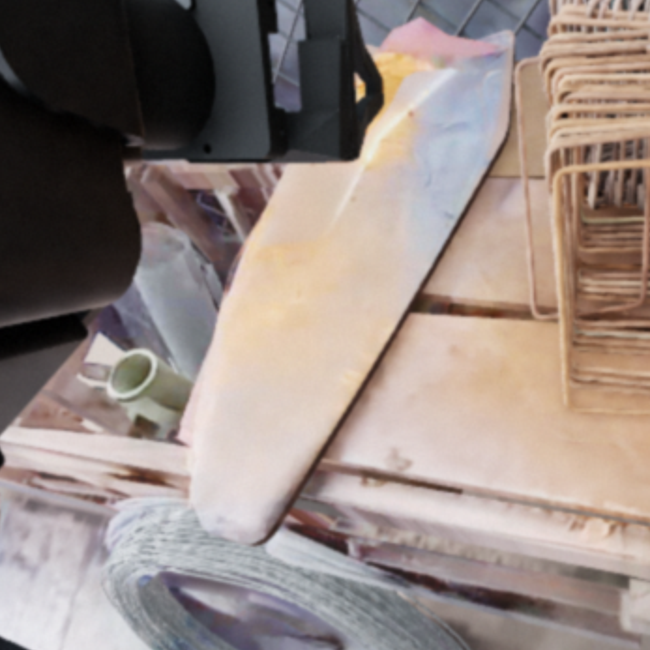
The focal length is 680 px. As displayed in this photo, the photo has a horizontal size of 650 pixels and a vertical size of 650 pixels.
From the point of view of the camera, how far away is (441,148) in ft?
2.487

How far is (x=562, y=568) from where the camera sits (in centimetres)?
138.7

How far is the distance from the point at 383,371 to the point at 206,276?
0.556 metres

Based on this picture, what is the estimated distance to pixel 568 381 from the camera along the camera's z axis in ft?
1.735

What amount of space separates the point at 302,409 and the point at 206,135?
1.192 feet

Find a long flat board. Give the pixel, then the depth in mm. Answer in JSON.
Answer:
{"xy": [266, 369], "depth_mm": 686}

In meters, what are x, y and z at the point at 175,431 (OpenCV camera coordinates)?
(-0.194, 0.153, 0.964)

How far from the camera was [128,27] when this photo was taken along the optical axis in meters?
0.264

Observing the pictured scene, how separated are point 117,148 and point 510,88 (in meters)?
0.616

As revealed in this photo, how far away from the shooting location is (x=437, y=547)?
154.5cm

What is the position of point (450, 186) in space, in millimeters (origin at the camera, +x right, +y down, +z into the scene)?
(137, -140, 723)

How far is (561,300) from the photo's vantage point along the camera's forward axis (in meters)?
0.505

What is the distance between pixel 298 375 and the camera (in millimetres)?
662

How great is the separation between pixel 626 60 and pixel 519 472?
1.050 ft

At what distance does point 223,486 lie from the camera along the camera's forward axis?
0.625 metres
